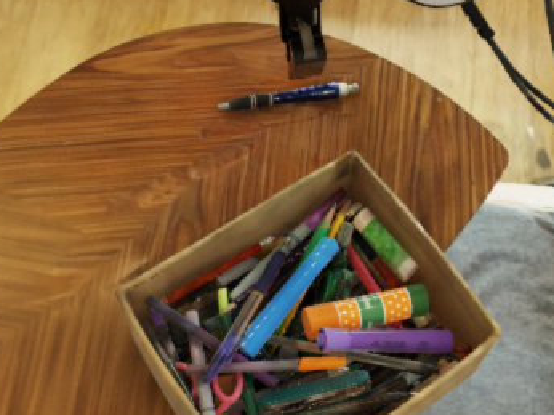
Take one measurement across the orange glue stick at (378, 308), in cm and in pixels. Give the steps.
Physical size ≈ 7.7 cm
Edge pixels: (339, 317), (428, 298)
Size in pixels = sqrt((428 - 339)^2 + (317 - 298)^2) = 91 px
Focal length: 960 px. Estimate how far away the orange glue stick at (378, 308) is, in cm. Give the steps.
Depth = focal length * physical size / size in pixels = 960 * 7.7 / 91 = 81.2 cm
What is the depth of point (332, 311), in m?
0.770
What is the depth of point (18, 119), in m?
0.916
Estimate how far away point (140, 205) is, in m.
0.890
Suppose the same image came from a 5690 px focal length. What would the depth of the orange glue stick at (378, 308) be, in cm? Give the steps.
Depth = focal length * physical size / size in pixels = 5690 * 7.7 / 91 = 481.5 cm
